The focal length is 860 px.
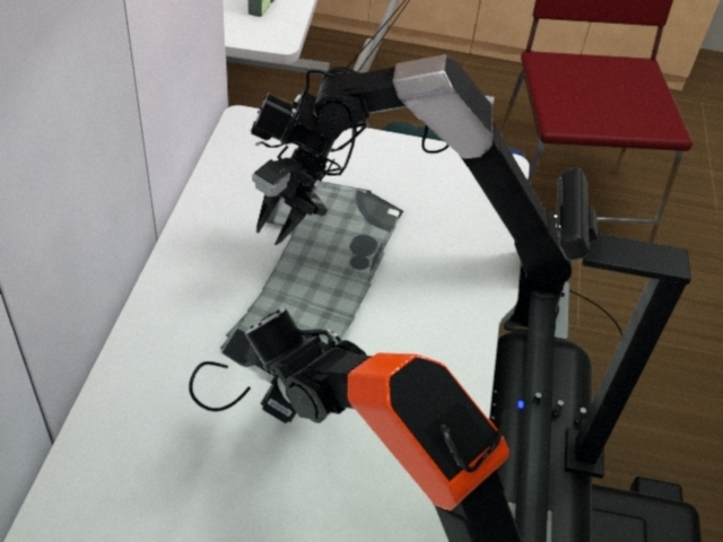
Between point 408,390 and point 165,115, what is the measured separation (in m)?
0.732

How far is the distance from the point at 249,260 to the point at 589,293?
4.356ft

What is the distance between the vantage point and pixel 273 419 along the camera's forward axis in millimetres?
1215

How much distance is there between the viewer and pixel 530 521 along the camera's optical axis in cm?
115.3

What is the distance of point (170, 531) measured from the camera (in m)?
1.090

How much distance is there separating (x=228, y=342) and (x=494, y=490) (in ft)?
1.378

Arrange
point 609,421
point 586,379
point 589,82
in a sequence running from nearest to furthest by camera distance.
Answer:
point 609,421
point 586,379
point 589,82

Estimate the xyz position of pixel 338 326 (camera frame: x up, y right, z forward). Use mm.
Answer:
(-86, -35, 1323)

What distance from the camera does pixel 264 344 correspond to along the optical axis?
1.036 meters

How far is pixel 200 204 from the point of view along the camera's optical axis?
59.29 inches

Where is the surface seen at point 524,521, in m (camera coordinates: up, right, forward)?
(-0.334, 0.218, 1.152)

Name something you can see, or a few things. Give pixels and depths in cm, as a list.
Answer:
- red chair [588, 111]: 228.4 cm

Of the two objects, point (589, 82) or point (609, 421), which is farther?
point (589, 82)

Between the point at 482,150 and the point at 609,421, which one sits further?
the point at 482,150

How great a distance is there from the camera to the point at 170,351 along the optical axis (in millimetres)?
1283

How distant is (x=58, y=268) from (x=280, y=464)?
15.30 inches

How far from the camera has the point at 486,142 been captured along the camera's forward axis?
4.091 ft

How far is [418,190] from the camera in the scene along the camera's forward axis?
1.576 metres
